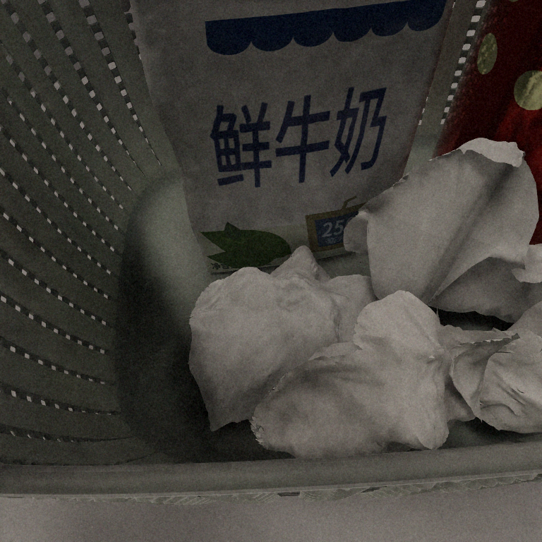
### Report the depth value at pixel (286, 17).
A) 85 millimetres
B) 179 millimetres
A

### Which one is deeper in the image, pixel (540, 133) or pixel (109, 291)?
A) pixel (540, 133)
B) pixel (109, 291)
B

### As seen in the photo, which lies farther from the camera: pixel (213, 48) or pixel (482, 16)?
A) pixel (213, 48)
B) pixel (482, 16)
B

